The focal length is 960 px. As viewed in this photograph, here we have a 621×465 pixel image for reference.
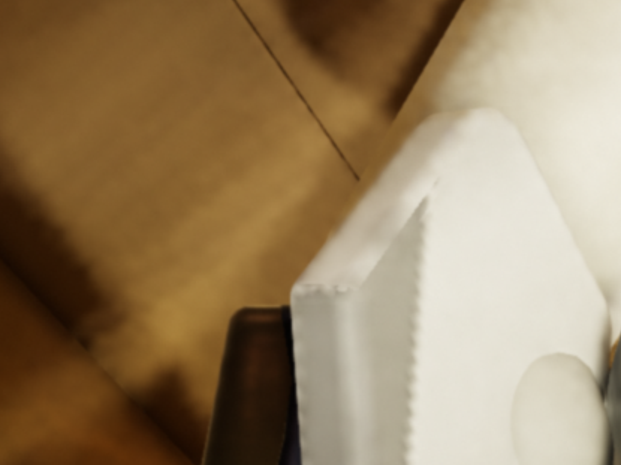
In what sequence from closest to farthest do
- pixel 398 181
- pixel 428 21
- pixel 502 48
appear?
pixel 398 181, pixel 502 48, pixel 428 21

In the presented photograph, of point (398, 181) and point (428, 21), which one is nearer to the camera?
point (398, 181)

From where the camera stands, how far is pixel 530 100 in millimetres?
99

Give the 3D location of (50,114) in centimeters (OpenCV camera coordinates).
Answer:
(-4.9, -2.2, 18.6)

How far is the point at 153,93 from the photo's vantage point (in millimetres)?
180

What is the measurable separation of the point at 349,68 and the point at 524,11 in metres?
0.07

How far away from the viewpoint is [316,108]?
177 millimetres

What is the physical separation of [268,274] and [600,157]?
0.10 metres

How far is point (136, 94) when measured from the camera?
0.593 feet

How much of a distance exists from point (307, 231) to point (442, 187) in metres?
0.12

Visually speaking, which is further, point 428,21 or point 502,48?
point 428,21

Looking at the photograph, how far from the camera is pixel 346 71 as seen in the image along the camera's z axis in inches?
6.79

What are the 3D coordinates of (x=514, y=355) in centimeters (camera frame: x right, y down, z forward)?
(1.7, 1.0, 8.0)

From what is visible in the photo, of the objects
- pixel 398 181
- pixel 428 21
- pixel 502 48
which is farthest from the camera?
pixel 428 21

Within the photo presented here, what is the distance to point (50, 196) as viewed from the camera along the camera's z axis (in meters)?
0.20

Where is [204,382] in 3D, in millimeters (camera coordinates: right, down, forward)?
(-23, 33, 210)

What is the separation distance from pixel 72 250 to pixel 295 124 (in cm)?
5.6

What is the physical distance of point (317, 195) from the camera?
7.23 inches

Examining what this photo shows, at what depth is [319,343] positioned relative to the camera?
0.07 m

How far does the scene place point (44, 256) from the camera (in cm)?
20.2

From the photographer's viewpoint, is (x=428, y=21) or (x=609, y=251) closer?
(x=609, y=251)
